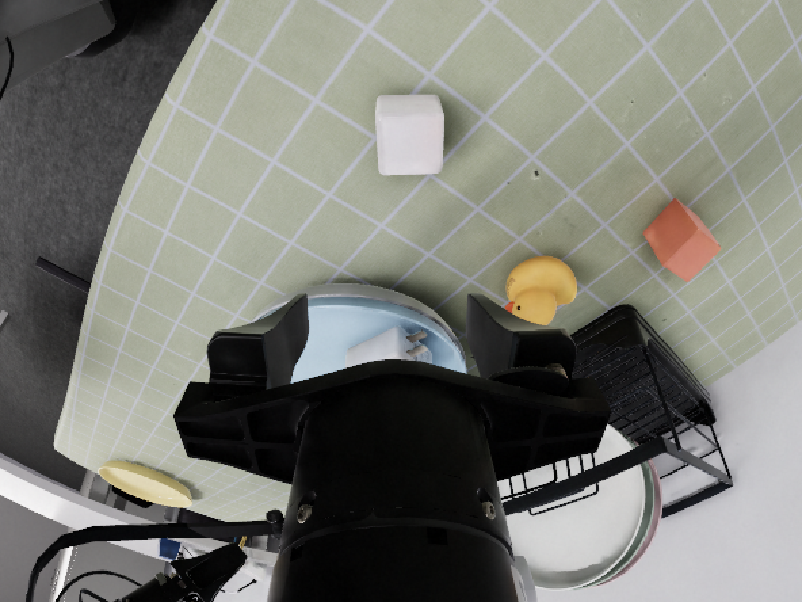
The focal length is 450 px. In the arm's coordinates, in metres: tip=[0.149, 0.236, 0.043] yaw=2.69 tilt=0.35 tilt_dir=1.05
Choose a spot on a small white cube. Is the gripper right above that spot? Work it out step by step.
Small white cube: pixel (421, 132)
Going straight down, the gripper lands at: (389, 217)
Error right in the picture ≈ 0.015 m
Error up in the picture ≈ 0.073 m
Picture right, in the arm's axes = (cos(yaw), sin(yaw)) = (cos(2.69), sin(2.69)) = (-0.900, 0.436)
Picture up, in the arm's axes = (-sin(yaw), cos(yaw)) = (-0.436, -0.900)
Move = error right × picture right + error up × picture up = 0.015 × (-0.900, 0.436) + 0.073 × (-0.436, -0.900) = (-0.045, -0.059) m
Goal = tip + move = (0.149, 0.236) + (-0.045, -0.059) = (0.104, 0.177) m
Length of the move = √((-0.045)² + (-0.059)²) = 0.074 m
Lined up (within 0.02 m)? 0.074 ≥ 0.02, so no
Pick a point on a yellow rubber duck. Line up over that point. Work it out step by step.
Yellow rubber duck: pixel (535, 284)
Going straight down, the gripper lands at: (389, 217)
Error right in the picture ≈ 0.098 m
Error up in the picture ≈ -0.037 m
Picture right, in the arm's axes = (cos(yaw), sin(yaw)) = (cos(2.69), sin(2.69)) = (-0.900, 0.436)
Picture up, in the arm's axes = (-sin(yaw), cos(yaw)) = (-0.436, -0.900)
Move = error right × picture right + error up × picture up = 0.098 × (-0.900, 0.436) + (-0.037) × (-0.436, -0.900) = (-0.072, 0.076) m
Goal = tip + move = (0.149, 0.236) + (-0.072, 0.076) = (0.077, 0.312) m
Length of the move = √((-0.072)² + 0.076²) = 0.105 m
Lined up before the move (within 0.02 m)? 0.105 ≥ 0.02, so no
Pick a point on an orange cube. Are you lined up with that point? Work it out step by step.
Orange cube: pixel (682, 228)
Going straight down, the gripper lands at: (389, 217)
Error right in the picture ≈ 0.190 m
Error up in the picture ≈ 0.018 m (measured in the arm's xy plane; from this camera angle, the point appears below the landing spot)
Picture right, in the arm's axes = (cos(yaw), sin(yaw)) = (cos(2.69), sin(2.69)) = (-0.900, 0.436)
Picture up, in the arm's axes = (-sin(yaw), cos(yaw)) = (-0.436, -0.900)
Move = error right × picture right + error up × picture up = 0.190 × (-0.900, 0.436) + 0.018 × (-0.436, -0.900) = (-0.179, 0.067) m
Goal = tip + move = (0.149, 0.236) + (-0.179, 0.067) = (-0.030, 0.303) m
Length of the move = √((-0.179)² + 0.067²) = 0.191 m
Lined up (within 0.02 m)? 0.191 ≥ 0.02, so no
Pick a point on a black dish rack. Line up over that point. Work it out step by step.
Black dish rack: pixel (613, 351)
Going straight down, the gripper lands at: (389, 217)
Error right in the picture ≈ 0.199 m
Error up in the picture ≈ -0.128 m
Picture right, in the arm's axes = (cos(yaw), sin(yaw)) = (cos(2.69), sin(2.69)) = (-0.900, 0.436)
Picture up, in the arm's axes = (-sin(yaw), cos(yaw)) = (-0.436, -0.900)
Move = error right × picture right + error up × picture up = 0.199 × (-0.900, 0.436) + (-0.128) × (-0.436, -0.900) = (-0.123, 0.202) m
Goal = tip + move = (0.149, 0.236) + (-0.123, 0.202) = (0.026, 0.438) m
Length of the move = √((-0.123)² + 0.202²) = 0.237 m
Lined up before the move (within 0.02 m)? 0.237 ≥ 0.02, so no
